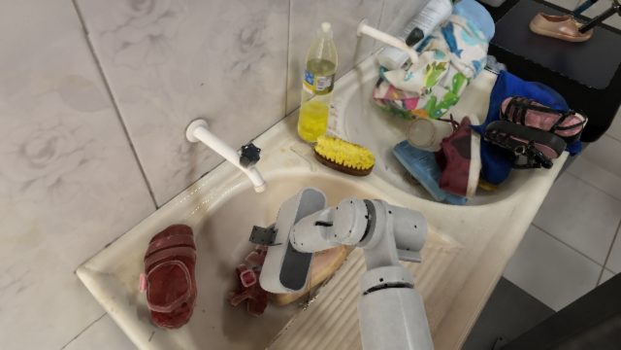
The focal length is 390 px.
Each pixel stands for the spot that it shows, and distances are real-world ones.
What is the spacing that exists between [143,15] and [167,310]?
377mm

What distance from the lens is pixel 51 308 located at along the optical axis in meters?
0.59

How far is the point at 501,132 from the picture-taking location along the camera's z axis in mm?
855

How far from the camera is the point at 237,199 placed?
29.75 inches

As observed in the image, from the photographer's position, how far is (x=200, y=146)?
0.66 metres

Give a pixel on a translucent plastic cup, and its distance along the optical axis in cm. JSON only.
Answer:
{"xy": [421, 131], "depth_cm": 92.2}

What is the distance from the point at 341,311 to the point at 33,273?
0.46m

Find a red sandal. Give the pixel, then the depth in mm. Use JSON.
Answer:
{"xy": [171, 253], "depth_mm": 592}

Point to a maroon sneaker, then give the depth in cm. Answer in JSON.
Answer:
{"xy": [455, 157], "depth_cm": 88.5}

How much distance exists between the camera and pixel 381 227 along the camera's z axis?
460 mm

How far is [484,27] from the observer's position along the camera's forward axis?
112.2 cm

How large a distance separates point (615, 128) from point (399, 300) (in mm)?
2079

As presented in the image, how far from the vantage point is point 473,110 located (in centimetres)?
103.4

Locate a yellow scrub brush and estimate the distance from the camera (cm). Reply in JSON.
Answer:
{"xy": [335, 155], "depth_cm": 77.0}

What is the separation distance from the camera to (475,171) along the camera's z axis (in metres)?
0.85

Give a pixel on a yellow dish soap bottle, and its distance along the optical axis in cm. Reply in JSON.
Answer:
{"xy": [312, 121], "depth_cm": 77.8}

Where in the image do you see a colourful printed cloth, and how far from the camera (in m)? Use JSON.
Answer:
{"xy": [456, 37], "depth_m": 0.997}

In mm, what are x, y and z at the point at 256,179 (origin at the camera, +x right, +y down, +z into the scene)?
(-77, 6, 567)

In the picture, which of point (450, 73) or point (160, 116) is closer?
point (160, 116)

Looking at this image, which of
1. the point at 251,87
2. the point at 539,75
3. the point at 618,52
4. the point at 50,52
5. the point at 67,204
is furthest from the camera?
the point at 618,52

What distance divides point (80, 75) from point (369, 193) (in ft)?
1.71

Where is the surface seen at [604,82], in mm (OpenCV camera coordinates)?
(792, -249, 1061)

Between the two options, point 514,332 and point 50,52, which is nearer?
point 50,52
